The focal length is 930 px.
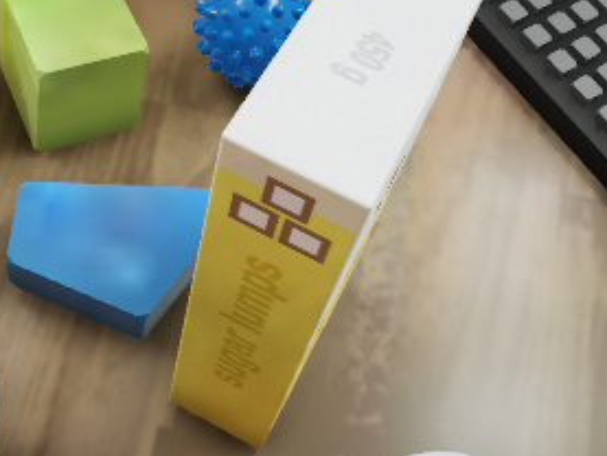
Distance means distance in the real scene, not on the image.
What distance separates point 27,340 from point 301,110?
0.184 meters

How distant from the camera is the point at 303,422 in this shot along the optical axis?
36.3 centimetres

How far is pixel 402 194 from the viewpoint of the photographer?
1.408 ft

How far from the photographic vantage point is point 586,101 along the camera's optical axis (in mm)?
453

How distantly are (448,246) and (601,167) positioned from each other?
0.090 meters

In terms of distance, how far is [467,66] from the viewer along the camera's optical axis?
0.479m

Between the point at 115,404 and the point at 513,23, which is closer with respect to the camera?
the point at 115,404

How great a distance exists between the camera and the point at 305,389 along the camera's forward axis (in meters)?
0.370

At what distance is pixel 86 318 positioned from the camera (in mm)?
368

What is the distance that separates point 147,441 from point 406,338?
115 mm

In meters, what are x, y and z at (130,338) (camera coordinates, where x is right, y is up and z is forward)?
(-0.069, -0.044, 0.367)

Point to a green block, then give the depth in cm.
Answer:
(62, 25), 38.0 cm

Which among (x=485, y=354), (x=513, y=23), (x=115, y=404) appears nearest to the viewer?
(x=115, y=404)

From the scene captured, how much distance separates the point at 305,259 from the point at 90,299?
0.138 metres

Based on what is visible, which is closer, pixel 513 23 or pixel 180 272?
pixel 180 272

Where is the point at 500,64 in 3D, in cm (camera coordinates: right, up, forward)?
(10.0, 8.3, 47.7)

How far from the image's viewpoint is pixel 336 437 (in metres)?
0.362

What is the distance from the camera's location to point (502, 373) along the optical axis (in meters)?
0.390
